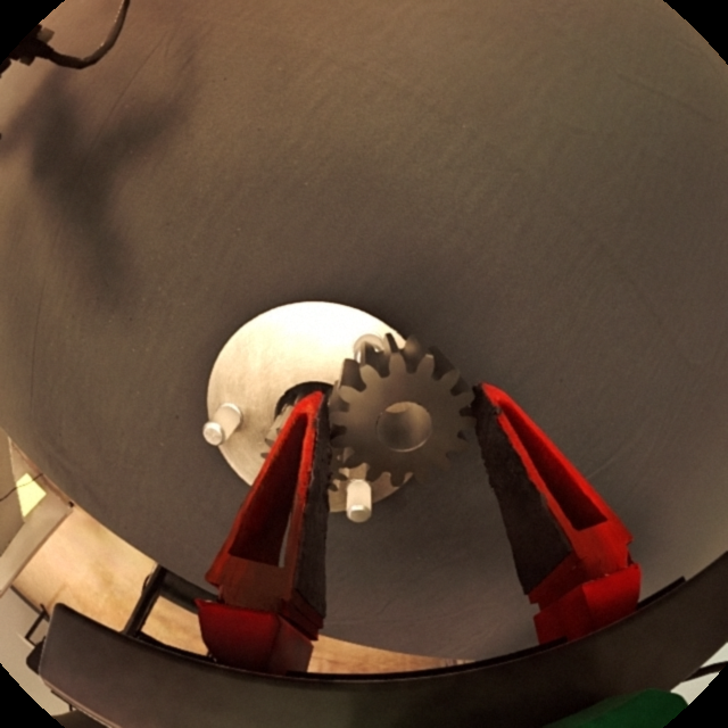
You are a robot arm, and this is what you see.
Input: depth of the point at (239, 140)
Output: Roughly 145 millimetres
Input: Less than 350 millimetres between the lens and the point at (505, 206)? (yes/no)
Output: Yes
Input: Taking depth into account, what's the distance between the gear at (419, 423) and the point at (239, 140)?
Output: Roughly 177 millimetres
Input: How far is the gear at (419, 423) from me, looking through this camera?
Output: Roughly 98 millimetres
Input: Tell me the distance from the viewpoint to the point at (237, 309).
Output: Roughly 173 millimetres
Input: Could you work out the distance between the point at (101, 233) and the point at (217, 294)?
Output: Roughly 106 millimetres
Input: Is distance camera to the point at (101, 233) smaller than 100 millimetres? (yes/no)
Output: No
